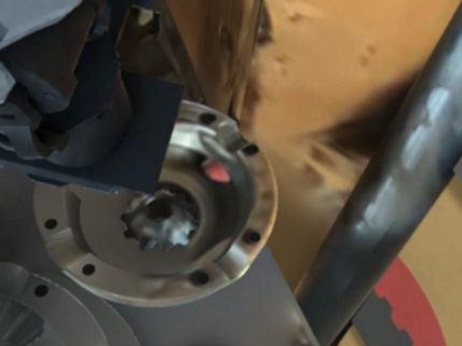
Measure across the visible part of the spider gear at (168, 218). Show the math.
Actual size ≈ 5.5 cm
Edge pixels: (124, 232), (195, 211)
Size in the image = √((195 − 124)² + (232 − 211)²) = 74 px
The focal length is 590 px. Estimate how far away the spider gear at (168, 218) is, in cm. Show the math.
Distance from the camera = focal length × actual size ÷ size in the image = 590 × 5.5 ÷ 74 = 43.9 cm
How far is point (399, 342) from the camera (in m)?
0.725
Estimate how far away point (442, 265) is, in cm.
61.2
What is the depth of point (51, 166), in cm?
31.6
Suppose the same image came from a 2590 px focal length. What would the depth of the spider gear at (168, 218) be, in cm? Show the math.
Distance from the camera = focal length × actual size ÷ size in the image = 2590 × 5.5 ÷ 74 = 192.5 cm
